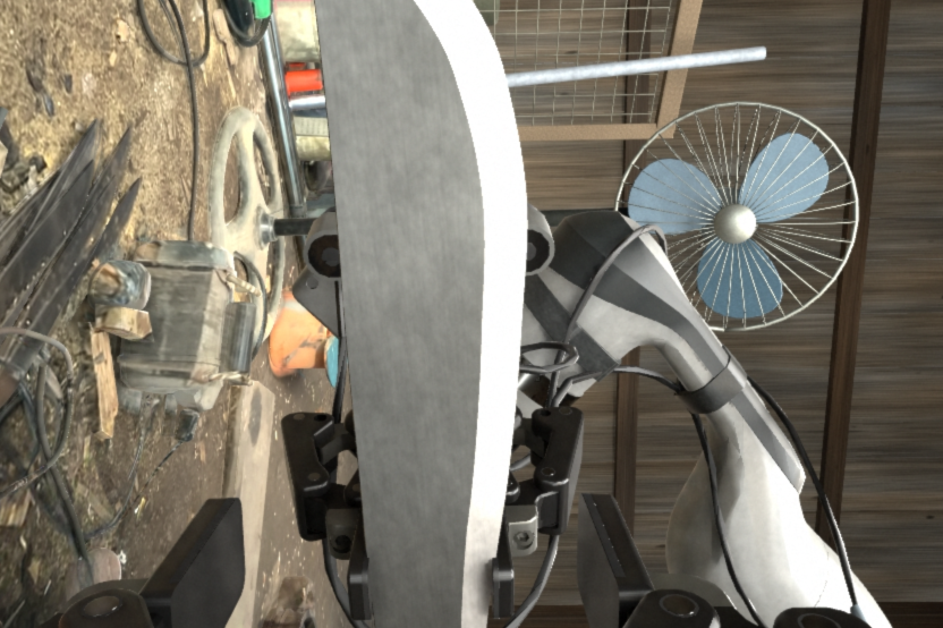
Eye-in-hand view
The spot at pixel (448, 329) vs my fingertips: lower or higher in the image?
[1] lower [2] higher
2
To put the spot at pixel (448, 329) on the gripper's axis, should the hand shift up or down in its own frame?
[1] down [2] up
2
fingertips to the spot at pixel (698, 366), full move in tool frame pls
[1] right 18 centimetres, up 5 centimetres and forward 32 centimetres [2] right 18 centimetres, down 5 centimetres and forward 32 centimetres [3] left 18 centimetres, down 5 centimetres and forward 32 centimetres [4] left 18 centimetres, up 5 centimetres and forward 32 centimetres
2
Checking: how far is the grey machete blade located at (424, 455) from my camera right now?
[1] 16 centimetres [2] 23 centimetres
2
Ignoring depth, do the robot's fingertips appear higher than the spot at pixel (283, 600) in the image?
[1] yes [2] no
1
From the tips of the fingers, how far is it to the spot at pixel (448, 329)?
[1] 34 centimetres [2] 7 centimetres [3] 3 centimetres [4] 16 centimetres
2
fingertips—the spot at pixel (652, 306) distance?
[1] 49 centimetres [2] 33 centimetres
2
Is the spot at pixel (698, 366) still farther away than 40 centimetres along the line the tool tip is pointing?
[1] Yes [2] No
2
